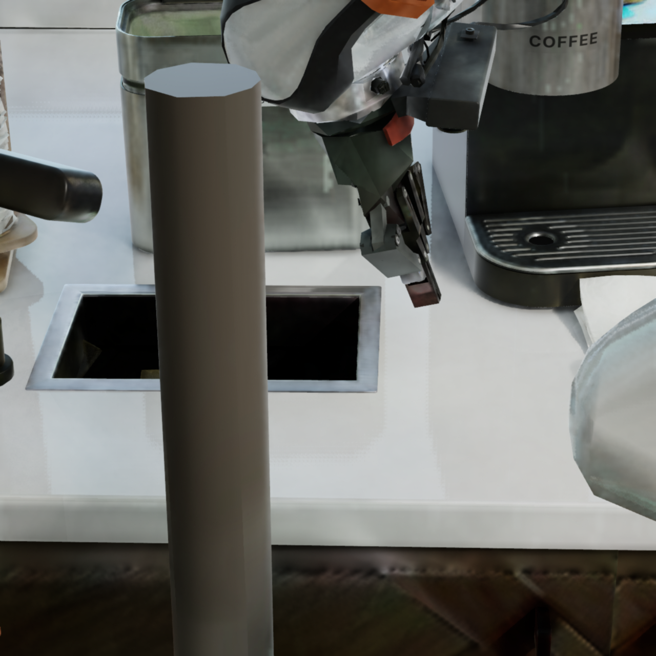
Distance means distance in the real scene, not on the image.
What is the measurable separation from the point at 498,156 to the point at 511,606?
0.450 m

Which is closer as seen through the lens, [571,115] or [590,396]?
[590,396]

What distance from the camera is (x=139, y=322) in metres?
1.601

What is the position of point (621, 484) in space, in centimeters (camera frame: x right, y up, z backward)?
(14.1, -7.5, -84.3)

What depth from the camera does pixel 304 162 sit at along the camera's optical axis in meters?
1.613

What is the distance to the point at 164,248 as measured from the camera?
535 millimetres

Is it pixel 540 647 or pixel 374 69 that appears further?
pixel 540 647

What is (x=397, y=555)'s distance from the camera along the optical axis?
1330 mm

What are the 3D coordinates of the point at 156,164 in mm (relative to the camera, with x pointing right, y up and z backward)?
(-51, 49, -525)

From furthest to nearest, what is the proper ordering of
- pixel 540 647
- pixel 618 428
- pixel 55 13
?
pixel 55 13, pixel 540 647, pixel 618 428

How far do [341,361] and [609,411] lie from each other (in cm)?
82.1

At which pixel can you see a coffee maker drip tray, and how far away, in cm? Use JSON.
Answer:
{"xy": [614, 247], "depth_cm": 156.2}

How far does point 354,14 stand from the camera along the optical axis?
1.017 m

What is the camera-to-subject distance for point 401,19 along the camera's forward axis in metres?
1.096

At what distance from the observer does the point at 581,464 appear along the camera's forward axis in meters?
0.859

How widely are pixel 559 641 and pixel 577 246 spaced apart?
379 mm

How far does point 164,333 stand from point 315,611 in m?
0.840

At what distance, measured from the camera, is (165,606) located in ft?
4.476
